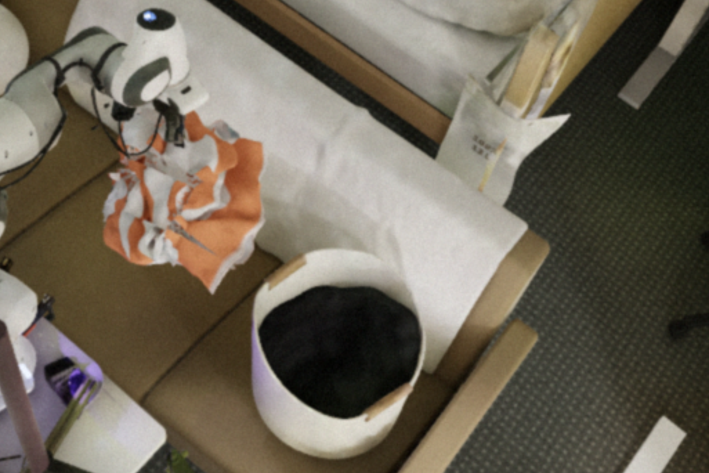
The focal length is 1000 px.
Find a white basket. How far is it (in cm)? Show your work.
Position in the image: (344, 441)
Edge pixels: (338, 249), (338, 459)
Apparent size = 459 - 249 = 210 px
Actual size ≈ 48.7 cm
Depth = focal length · actual size / apparent size = 1000 · 48.7 / 210 = 231.9 cm
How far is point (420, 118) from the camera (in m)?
3.06
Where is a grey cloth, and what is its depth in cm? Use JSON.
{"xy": [578, 8], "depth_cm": 263.2}
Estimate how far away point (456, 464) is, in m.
2.92
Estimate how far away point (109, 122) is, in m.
2.87
